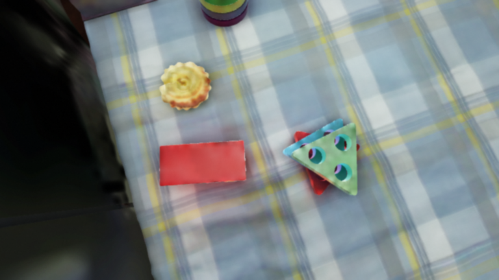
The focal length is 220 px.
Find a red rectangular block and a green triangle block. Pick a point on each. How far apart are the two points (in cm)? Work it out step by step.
Red rectangular block: at (229, 157), depth ≈ 15.7 cm
Green triangle block: at (299, 155), depth ≈ 16.1 cm
Gap in the image plane ≈ 5.0 cm
Depth gap = 16.1 - 15.7 = 0.4 cm
Total distance = √(gap in the image plane² + depth gap²) = √(5.0² + 0.4²) = 5.0 cm
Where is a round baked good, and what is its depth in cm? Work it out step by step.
Position in the image: (188, 93)
Edge pixels: (161, 86), (210, 86)
Size in pixels = 210 - 161 = 49 px
Real size ≈ 4.1 cm
Distance = focal length × real size / size in pixels = 220 × 4.1 / 49 = 18.4 cm
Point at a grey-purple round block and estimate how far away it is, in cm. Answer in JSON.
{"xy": [223, 15], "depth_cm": 19.4}
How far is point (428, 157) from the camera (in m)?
0.185
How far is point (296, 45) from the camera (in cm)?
20.5
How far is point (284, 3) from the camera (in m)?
0.213
